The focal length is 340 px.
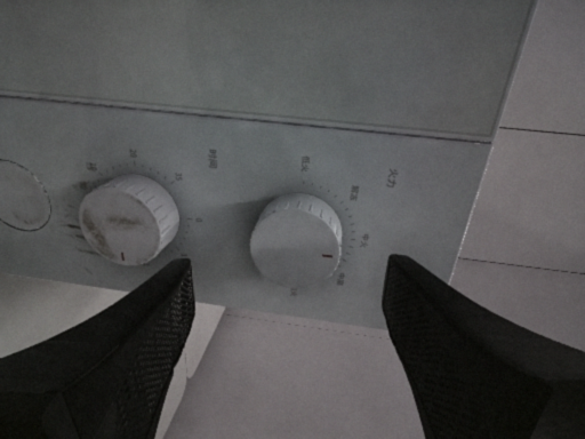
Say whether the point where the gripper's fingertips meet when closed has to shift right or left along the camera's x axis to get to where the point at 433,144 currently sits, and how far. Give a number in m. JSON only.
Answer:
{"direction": "right", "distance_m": 0.055}

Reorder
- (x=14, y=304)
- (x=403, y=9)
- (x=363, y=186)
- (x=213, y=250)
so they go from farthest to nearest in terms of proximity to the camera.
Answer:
(x=14, y=304) → (x=213, y=250) → (x=363, y=186) → (x=403, y=9)

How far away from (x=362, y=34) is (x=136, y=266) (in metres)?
0.148

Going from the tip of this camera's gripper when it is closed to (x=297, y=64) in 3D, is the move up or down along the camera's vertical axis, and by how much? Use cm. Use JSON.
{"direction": "up", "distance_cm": 7.9}

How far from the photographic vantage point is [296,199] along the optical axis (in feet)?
0.466

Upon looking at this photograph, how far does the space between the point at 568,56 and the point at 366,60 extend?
1029 millimetres

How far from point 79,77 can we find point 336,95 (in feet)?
0.344

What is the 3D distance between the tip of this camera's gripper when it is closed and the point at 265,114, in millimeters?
65

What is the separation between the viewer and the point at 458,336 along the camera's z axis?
0.074 meters

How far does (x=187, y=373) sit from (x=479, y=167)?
582mm

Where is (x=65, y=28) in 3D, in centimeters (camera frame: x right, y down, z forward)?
(-8.8, -7.4, 13.4)

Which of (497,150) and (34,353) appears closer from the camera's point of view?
(34,353)

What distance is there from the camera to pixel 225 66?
0.432ft

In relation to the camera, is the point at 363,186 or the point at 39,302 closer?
the point at 363,186

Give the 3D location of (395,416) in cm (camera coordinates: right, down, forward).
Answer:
(17.0, 32.5, 56.8)

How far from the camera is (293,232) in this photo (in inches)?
5.40

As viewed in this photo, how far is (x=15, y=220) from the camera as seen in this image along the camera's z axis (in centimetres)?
17.5

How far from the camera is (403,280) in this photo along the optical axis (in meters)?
0.106

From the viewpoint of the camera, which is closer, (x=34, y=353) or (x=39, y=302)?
(x=34, y=353)

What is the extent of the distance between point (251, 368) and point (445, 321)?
0.618 m

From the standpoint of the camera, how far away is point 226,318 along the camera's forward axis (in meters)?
0.749

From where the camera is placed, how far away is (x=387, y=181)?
0.141 m

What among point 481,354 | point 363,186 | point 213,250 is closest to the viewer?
point 481,354

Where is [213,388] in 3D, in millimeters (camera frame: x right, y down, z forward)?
(-136, 289, 592)

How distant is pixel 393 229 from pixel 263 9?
0.099 meters

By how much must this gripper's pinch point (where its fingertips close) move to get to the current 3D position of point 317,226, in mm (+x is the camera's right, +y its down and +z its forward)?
(10, -19, 11)

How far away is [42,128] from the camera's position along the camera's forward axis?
0.499 ft
